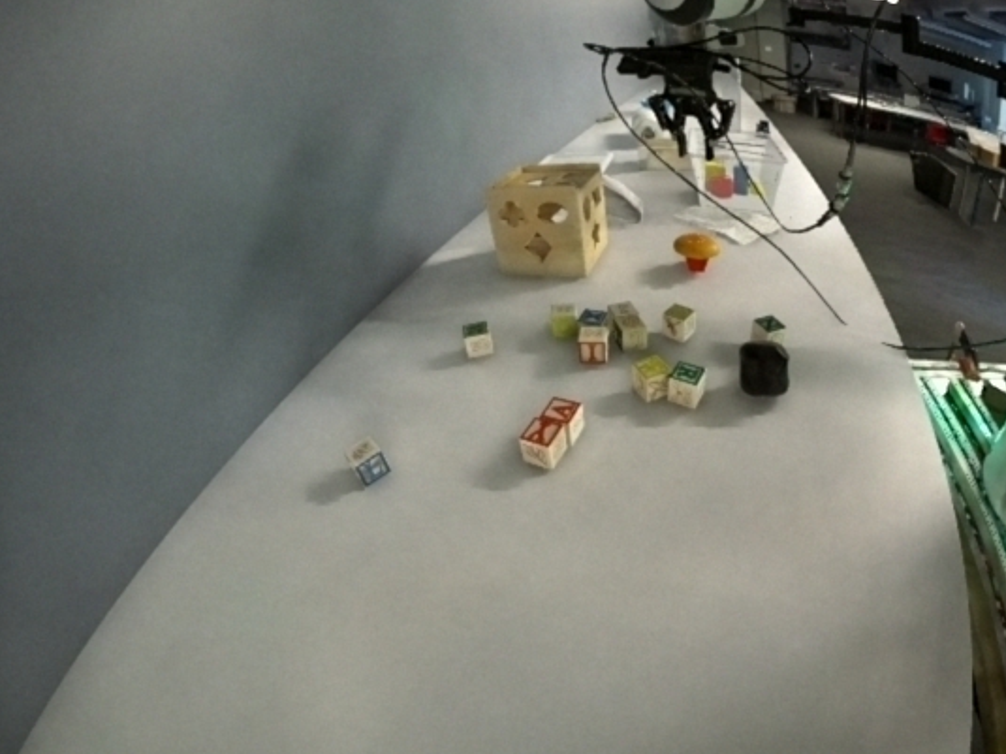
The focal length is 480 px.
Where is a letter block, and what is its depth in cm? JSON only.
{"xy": [546, 435], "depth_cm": 40.7}
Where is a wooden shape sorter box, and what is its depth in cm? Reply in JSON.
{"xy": [574, 243], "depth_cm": 63.1}
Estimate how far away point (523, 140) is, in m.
1.12
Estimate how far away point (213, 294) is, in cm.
47.0
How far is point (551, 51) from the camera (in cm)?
120.5
